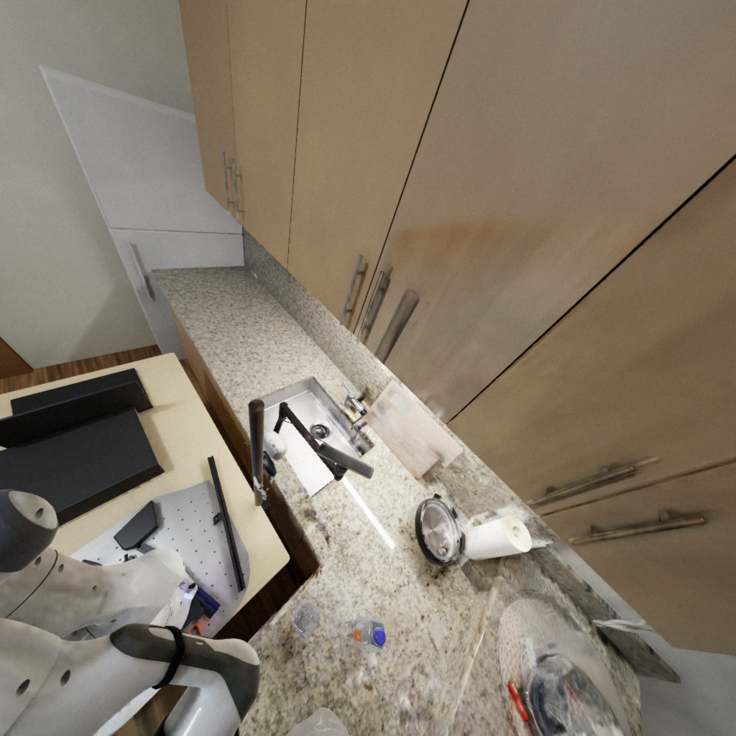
Input: The spot at 452,474 is it farther from camera than the spot at 566,21? Write 1 for yes and 0 for no.
Output: 1
Input: Need the farther of the power brick seen at 145,520 and the cupboard door seen at 371,55 from the camera.
Output: The power brick.
Input: What's the z-distance of the spot at 331,362 from the camera?
Output: 152.6 cm.
Input: Tell me the distance between the camera and the spot at 265,570.
Output: 80.1 cm.
